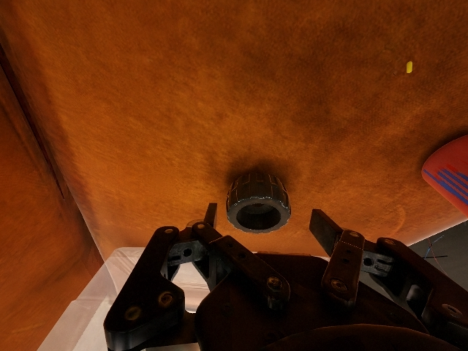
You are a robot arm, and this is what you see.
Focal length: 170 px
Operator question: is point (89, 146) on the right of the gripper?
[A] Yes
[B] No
B
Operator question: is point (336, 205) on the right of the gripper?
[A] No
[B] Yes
B
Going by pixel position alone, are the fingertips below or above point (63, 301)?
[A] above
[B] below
A
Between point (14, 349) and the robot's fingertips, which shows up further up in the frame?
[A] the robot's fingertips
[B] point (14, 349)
A
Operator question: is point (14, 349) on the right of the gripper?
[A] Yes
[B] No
B
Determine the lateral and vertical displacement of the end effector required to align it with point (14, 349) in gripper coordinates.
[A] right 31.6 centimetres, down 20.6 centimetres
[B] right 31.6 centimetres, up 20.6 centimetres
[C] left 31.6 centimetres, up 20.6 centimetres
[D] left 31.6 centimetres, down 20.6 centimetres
D
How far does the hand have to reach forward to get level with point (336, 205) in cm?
1.6 centimetres.
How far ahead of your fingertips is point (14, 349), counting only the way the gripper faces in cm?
0.9 centimetres.
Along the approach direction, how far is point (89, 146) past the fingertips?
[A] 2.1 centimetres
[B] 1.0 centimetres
B
